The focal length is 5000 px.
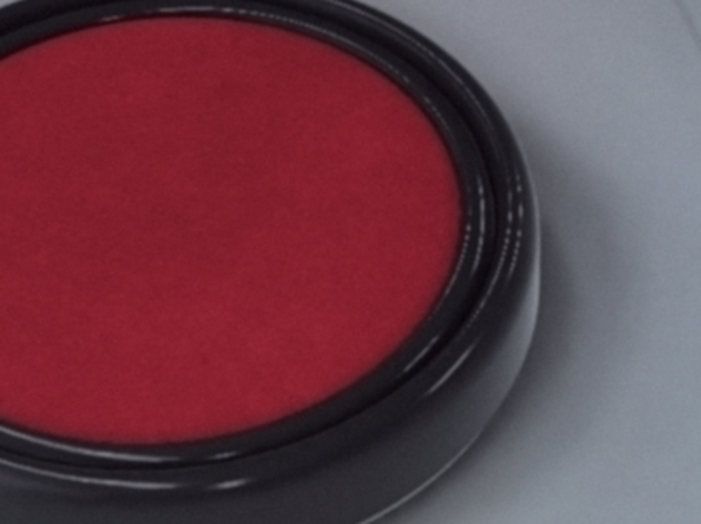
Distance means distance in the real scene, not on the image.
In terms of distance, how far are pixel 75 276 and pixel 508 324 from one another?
40 mm

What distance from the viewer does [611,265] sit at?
18.69 inches

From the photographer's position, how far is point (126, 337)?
45.3 cm

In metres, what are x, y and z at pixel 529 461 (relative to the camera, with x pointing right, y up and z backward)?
(0.016, -0.018, -0.458)

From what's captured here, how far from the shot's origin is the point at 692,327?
46.9 cm

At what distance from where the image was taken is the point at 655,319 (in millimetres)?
470

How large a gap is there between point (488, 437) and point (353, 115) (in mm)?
35

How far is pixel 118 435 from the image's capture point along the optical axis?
0.45 metres

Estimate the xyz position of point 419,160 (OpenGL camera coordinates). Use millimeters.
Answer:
(6, 10, -468)

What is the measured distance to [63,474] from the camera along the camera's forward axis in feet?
1.45

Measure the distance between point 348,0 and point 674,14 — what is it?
0.04 m

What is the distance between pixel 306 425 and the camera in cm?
44.5

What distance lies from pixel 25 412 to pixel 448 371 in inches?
1.50

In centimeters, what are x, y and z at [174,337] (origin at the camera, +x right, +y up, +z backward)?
(-1.6, -0.7, -45.3)

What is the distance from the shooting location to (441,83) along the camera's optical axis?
1.562 feet

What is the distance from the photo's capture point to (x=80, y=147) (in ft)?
1.54

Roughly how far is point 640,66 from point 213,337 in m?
0.06
